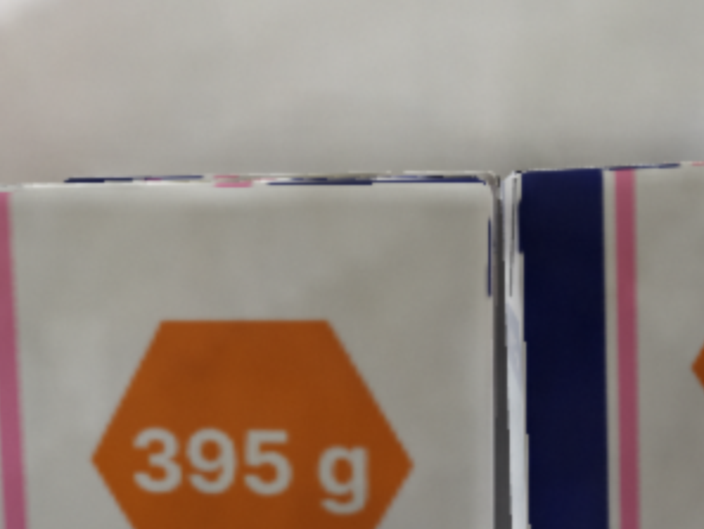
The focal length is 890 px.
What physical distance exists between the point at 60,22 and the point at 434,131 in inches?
2.81

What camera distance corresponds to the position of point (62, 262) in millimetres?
87

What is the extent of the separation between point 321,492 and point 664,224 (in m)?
0.061

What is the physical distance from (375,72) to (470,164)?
2.3 cm

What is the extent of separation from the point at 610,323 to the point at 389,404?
1.85 inches

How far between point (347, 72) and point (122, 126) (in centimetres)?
4.3

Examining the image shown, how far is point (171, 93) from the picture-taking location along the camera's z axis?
0.164m

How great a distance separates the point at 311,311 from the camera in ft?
0.277

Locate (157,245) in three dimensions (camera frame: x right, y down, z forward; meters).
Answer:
(-0.019, -0.002, 0.086)

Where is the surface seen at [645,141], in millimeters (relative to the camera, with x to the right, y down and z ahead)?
(51, -21, 155)

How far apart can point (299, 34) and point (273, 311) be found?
88mm

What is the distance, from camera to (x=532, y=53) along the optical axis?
15.6 centimetres

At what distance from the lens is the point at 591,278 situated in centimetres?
11.9

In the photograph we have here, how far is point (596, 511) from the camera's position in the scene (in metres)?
0.121

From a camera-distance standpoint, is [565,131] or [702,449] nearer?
[702,449]

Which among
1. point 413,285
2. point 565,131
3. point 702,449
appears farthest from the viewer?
point 565,131

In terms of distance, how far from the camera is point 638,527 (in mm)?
121

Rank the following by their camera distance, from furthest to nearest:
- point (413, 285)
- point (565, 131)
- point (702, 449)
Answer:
point (565, 131) → point (702, 449) → point (413, 285)

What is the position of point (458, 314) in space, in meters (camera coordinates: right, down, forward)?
(0.010, 0.005, 0.083)

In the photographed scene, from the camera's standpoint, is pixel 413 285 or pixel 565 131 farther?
pixel 565 131

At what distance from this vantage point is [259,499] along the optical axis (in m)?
0.086

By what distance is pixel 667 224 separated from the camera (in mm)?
118
